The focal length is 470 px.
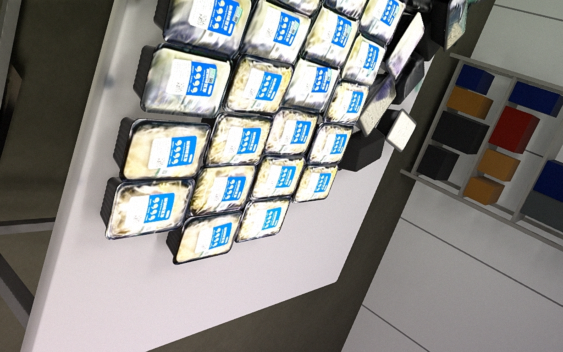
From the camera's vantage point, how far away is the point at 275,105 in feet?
3.45

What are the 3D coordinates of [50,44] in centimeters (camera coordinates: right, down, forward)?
(-70.5, -40.1, 144.1)

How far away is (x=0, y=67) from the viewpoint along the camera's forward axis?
116.8cm

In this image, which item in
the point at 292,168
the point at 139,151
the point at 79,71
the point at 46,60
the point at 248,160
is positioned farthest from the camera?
the point at 79,71

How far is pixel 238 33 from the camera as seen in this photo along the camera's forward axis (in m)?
0.88

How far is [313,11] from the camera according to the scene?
101.0 centimetres

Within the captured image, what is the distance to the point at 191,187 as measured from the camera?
97.2cm

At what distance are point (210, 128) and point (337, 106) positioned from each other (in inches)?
16.51

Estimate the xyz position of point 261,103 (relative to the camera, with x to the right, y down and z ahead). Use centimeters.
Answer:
(-4.2, -15.6, 101.1)

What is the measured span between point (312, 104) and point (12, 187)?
1.05 m

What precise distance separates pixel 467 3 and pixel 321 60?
594 mm

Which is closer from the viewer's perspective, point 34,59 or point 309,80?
point 309,80

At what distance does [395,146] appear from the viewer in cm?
165.3

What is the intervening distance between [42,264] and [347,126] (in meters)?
1.25

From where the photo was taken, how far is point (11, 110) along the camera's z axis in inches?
52.30

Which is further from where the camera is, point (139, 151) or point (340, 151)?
point (340, 151)

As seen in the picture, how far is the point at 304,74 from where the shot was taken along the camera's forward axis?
108.2cm
